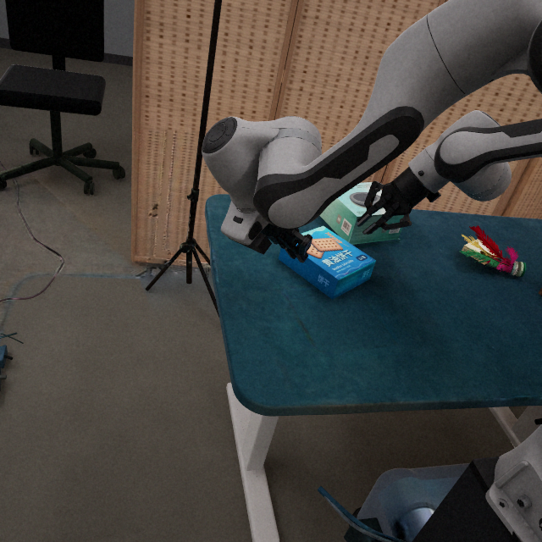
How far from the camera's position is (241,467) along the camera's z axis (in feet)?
4.779

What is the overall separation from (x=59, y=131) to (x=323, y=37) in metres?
1.489

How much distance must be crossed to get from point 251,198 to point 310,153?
0.444 ft

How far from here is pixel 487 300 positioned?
1.147 m

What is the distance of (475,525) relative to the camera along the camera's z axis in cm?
76.5

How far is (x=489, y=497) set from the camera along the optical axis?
0.706 m

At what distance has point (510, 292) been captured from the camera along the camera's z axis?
1.194m

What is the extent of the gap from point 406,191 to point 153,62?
3.622 ft

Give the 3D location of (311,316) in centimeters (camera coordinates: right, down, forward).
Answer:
(8.0, 9.0, 97.5)

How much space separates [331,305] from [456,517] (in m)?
0.433

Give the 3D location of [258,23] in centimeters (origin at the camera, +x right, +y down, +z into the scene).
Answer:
(-4.1, -82.5, 163.7)

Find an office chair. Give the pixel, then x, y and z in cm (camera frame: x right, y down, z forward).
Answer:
(76, 91), at (-91.4, -84.2, 231.0)

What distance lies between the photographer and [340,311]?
100.7 centimetres

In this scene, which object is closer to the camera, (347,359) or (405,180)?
(347,359)

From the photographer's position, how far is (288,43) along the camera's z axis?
167.4cm

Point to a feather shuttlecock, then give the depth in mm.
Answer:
[520, 270], 1237 mm

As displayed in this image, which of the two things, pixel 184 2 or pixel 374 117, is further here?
pixel 184 2

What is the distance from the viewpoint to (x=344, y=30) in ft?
5.487

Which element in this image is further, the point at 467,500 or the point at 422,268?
the point at 422,268

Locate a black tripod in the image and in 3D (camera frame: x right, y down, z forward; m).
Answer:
(189, 245), at (-0.325, -0.103, 1.955)
